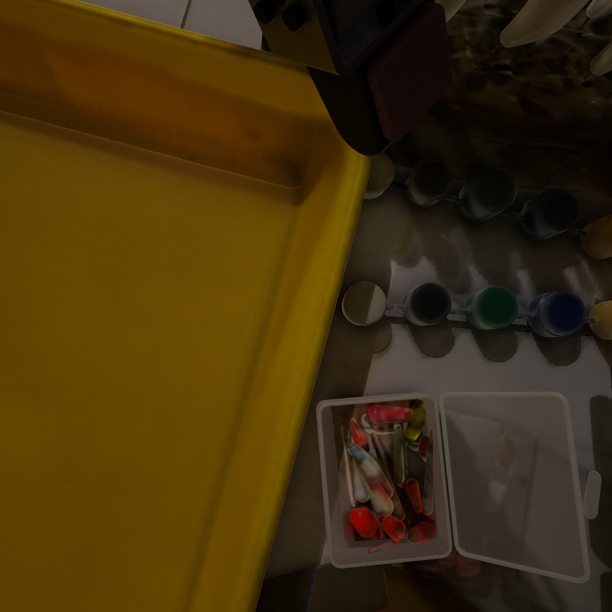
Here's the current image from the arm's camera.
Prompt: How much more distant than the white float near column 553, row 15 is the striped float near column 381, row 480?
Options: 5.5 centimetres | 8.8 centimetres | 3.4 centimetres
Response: 5.5 centimetres

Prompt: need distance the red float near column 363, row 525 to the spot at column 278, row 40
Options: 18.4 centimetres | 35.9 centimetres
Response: 18.4 centimetres

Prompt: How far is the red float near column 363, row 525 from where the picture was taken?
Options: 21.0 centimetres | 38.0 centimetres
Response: 21.0 centimetres

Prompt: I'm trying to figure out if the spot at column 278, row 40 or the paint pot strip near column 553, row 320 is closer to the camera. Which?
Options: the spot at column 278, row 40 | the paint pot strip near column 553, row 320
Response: the spot at column 278, row 40

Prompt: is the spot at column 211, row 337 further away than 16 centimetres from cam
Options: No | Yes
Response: Yes

